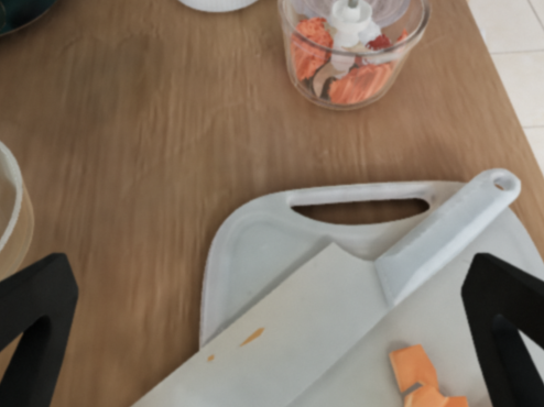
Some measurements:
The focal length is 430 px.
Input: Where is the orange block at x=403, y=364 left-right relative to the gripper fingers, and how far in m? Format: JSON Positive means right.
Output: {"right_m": 0.07}
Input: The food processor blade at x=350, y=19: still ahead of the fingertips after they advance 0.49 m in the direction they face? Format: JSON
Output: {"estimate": false}
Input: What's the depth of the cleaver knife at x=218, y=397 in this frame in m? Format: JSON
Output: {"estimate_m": 0.22}
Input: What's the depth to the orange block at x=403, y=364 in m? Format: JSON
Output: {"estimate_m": 0.22}
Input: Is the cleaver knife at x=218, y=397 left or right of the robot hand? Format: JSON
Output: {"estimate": "left"}
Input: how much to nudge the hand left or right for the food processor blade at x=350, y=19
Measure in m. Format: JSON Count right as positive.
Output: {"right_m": 0.06}
